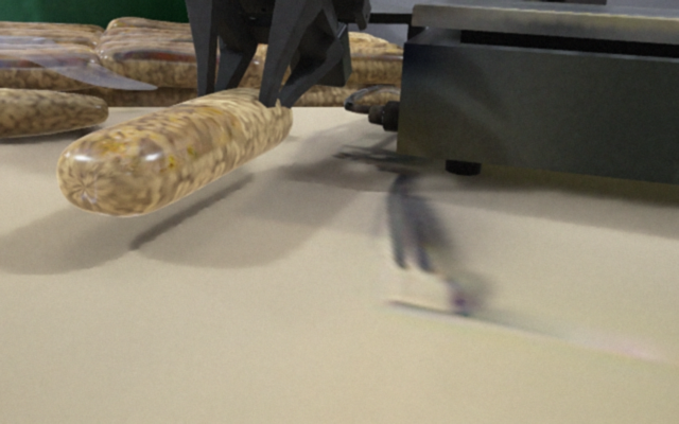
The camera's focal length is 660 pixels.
Operator: How far is the dark power cord at pixel (364,108) from the translucent plastic strip at pixel (34,48) (inches)? Just the number.
Robot: 11.5
Operator: Compute the depth of the point at (344,81) in camera coordinates. I need it in inches. Just the number.
Robot: 18.6
Operator: please estimate depth for the translucent plastic strip at pixel (34,48)
I need it in inches. Just the number.
Robot: 21.7
